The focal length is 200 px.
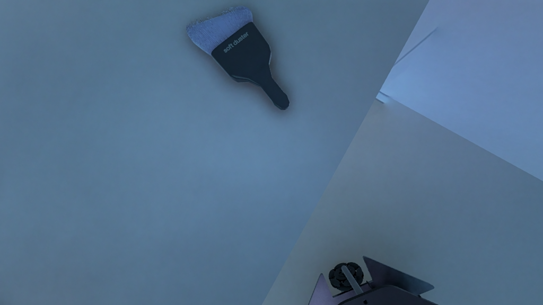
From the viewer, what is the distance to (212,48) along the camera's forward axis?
166 millimetres

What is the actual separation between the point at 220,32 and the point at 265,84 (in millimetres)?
57

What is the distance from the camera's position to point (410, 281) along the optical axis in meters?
0.746

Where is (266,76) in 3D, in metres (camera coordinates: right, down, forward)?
(-0.004, -0.062, 0.164)

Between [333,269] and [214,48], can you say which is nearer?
[214,48]

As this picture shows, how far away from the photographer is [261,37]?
0.163 metres

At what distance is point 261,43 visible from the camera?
0.162 meters

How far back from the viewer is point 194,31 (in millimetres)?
166

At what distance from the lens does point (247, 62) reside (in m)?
0.161

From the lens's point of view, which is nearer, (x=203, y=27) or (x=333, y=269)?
(x=203, y=27)

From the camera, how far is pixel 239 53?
6.37 inches

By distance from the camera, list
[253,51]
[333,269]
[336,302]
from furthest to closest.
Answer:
[333,269]
[336,302]
[253,51]

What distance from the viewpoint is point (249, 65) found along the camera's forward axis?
0.161 metres

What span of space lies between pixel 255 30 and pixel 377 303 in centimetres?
73.3

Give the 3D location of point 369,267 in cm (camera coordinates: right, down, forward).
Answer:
(36.8, 42.9, 75.4)

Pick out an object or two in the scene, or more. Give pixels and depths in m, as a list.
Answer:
- small black brush [246,62]: 0.161 m

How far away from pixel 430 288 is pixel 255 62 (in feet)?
3.323

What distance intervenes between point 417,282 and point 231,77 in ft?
3.214
